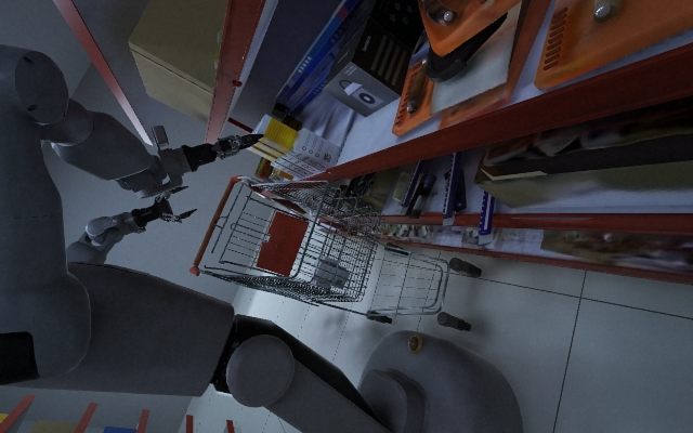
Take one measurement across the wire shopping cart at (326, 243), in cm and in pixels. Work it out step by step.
Real size ≈ 100.6 cm
Edge pixels: (213, 215), (449, 275)
Size in the image = √((449 - 213)² + (275 - 215)²) = 244 px
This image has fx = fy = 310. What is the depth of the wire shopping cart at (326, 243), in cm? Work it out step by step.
Distance = focal length × real size / size in the image = 310 × 100.6 / 244 = 127.8 cm
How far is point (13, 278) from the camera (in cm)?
39.4
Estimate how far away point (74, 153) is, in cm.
51.5
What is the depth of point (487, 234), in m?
0.716
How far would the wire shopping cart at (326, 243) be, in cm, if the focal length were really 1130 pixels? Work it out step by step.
Distance = focal length × real size / size in the image = 1130 × 100.6 / 244 = 465.9 cm
